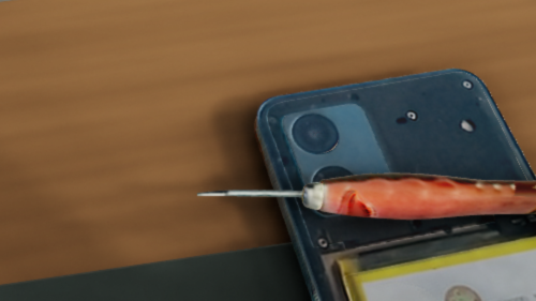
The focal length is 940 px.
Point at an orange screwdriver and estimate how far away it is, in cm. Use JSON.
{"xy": [346, 192], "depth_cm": 25.1}
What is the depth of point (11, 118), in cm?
27.7
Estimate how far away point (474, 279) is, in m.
0.251
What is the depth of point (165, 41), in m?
0.302
